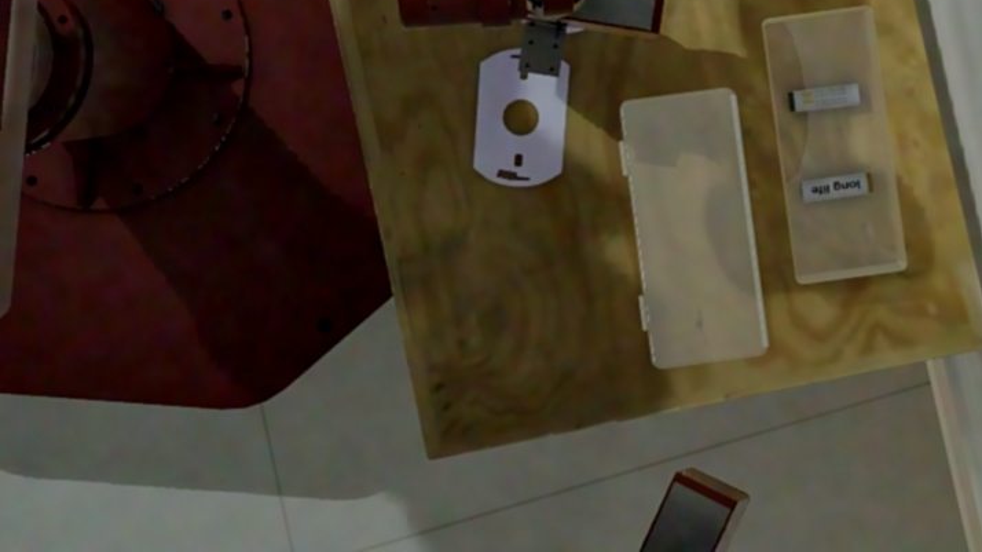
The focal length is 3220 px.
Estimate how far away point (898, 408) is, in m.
2.90
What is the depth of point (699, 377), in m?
2.20
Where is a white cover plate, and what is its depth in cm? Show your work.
Position in the image: (538, 170)
Endpoints: (477, 114), (565, 120)
Apparent span = sqrt((565 - 477)^2 + (120 - 114)^2) = 88 px
Physical span: about 6.0 cm
Distance = focal length * physical span / apparent span = 3220 * 6.0 / 88 = 219.5 cm
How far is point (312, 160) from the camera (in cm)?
267.6
